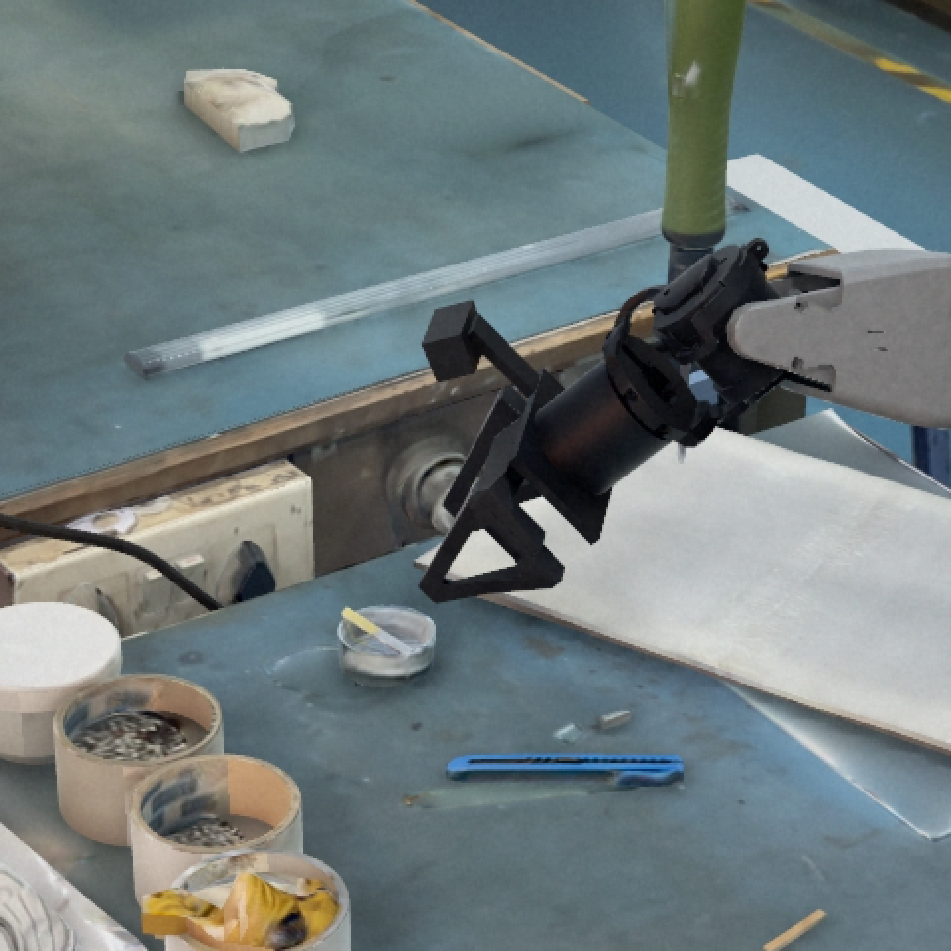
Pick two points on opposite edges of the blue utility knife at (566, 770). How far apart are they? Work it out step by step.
Actual span ~ 12.7 cm
Opposite edges: (445, 770), (683, 770)
Span in the image = 683 - 445 = 238 px
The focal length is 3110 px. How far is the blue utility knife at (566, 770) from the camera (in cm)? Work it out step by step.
Distance from the camera = focal length * actual span / span in the image = 3110 * 12.7 / 238 = 166.0 cm
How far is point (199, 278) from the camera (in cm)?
219.3
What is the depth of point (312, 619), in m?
1.80
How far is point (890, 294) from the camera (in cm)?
160.7
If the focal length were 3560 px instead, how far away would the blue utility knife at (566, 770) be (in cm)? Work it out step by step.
Distance from the camera = focal length * actual span / span in the image = 3560 * 12.7 / 238 = 190.0 cm
